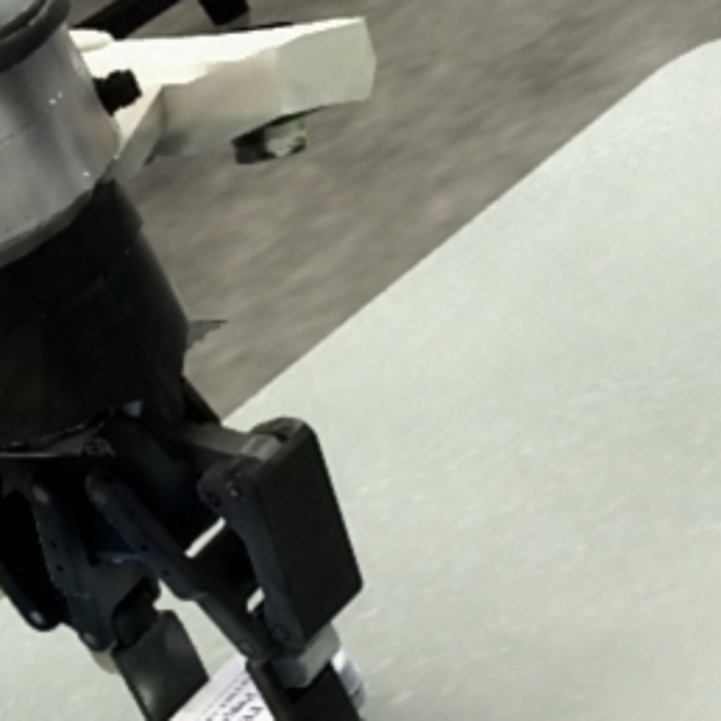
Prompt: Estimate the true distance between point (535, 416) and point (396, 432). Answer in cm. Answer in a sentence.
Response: Point (535, 416) and point (396, 432) are 5.7 centimeters apart.

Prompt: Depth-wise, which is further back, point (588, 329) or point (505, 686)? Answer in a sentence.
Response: Between point (588, 329) and point (505, 686), the more distant from the lens is point (588, 329).

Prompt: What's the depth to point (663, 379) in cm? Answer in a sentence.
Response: The distance from the camera to point (663, 379) is 113.2 centimeters.

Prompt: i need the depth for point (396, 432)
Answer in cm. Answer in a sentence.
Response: The z-distance from the camera to point (396, 432) is 118.5 centimeters.

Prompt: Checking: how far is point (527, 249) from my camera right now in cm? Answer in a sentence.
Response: The distance from the camera to point (527, 249) is 126.4 centimeters.

